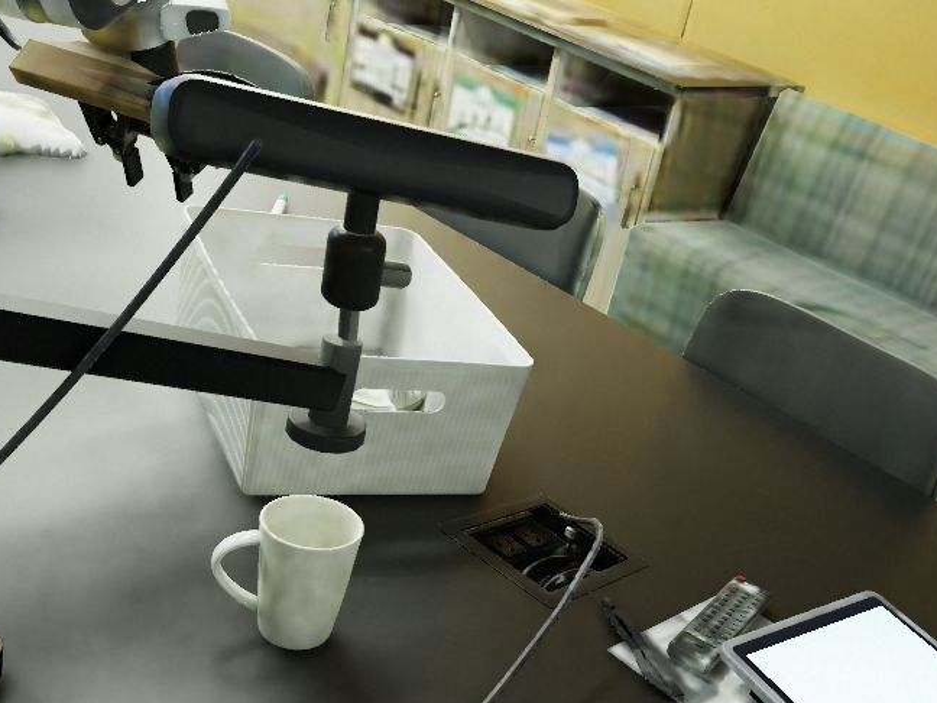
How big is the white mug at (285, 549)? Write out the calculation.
Actual span ≈ 11.7 cm
Opposite edges: (259, 630), (304, 495)
Apparent span = √((304 - 259)² + (630 - 495)²) = 142 px
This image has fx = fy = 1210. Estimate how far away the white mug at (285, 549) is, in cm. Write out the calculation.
Depth = focal length × actual span / apparent span = 1210 × 11.7 / 142 = 99.7 cm
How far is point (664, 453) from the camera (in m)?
1.53
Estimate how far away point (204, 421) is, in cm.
129.1
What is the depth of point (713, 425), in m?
1.65
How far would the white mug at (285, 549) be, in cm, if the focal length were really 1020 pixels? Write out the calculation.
Depth = focal length × actual span / apparent span = 1020 × 11.7 / 142 = 84.0 cm
